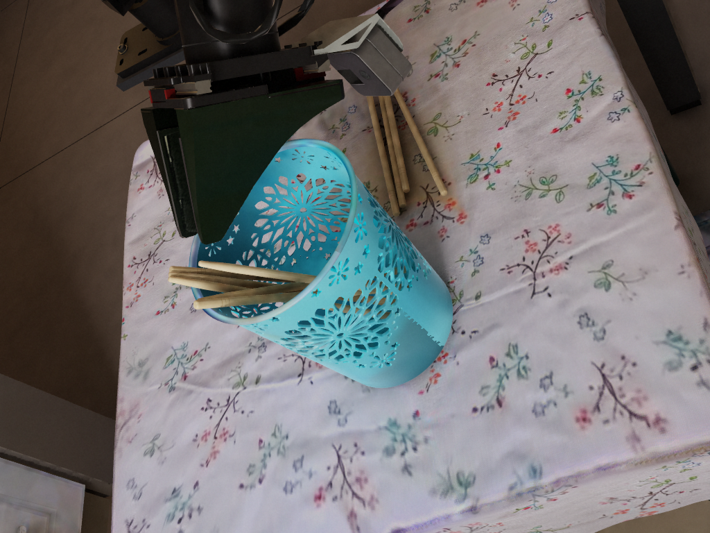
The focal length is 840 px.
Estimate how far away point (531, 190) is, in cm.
61.3
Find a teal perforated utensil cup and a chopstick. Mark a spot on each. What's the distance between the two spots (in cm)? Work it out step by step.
Teal perforated utensil cup: at (367, 241), depth: about 50.1 cm
Chopstick: at (401, 167), depth: about 69.1 cm
Offset in the image plane: about 7.4 cm
Depth offset = 69.1 - 50.1 = 19.0 cm
Total distance = sqrt(offset in the image plane^2 + depth offset^2) = sqrt(7.4^2 + 19.0^2) = 20.4 cm
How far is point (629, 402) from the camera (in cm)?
50.2
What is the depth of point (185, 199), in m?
0.51
